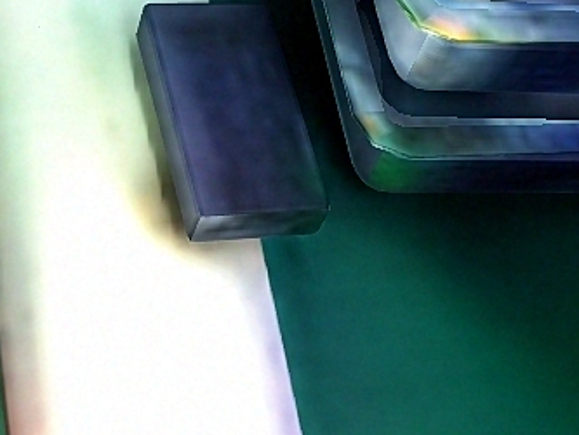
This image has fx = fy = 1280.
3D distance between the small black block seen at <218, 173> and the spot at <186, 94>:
0.6 inches
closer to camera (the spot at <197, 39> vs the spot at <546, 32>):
the spot at <546, 32>
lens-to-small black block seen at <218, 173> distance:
8.7 inches
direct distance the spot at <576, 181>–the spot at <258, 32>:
2.6 inches
